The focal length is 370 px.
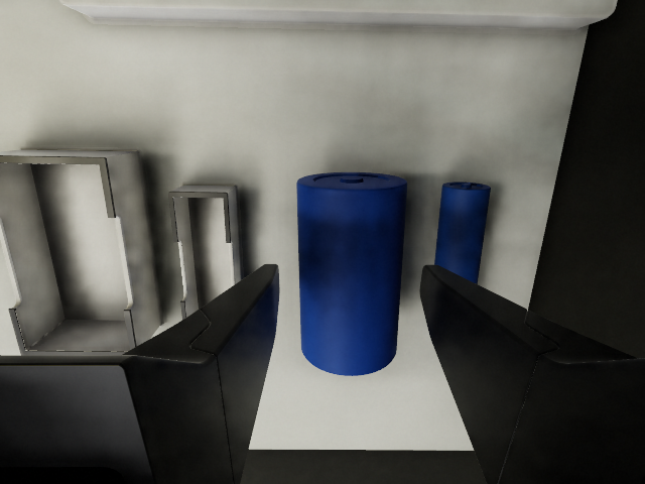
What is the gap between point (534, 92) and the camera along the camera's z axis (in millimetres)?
119

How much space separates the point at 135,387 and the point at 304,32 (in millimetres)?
110

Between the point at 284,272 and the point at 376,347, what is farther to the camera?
the point at 284,272

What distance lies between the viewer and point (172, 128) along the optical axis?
0.399 ft

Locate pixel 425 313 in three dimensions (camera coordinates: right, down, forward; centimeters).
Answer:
(3.0, 2.0, 10.7)

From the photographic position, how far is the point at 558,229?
0.141 m

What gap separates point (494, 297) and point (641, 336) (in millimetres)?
122

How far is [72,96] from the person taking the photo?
0.388 ft

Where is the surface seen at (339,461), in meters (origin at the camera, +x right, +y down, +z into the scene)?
(0.008, 0.103, 0.175)

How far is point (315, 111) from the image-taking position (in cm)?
12.0

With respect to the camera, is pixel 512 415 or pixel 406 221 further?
pixel 406 221

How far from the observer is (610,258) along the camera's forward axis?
0.474 feet

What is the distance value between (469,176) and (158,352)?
11.0 centimetres

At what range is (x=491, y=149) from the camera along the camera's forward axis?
0.125m

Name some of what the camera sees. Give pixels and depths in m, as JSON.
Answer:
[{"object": "thin blue cylinder", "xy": [464, 228], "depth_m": 0.118}, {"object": "large blue cylinder", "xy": [367, 284], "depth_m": 0.104}]

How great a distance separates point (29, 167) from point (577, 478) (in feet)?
0.535

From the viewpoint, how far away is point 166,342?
64 mm

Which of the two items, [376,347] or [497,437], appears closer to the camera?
[497,437]
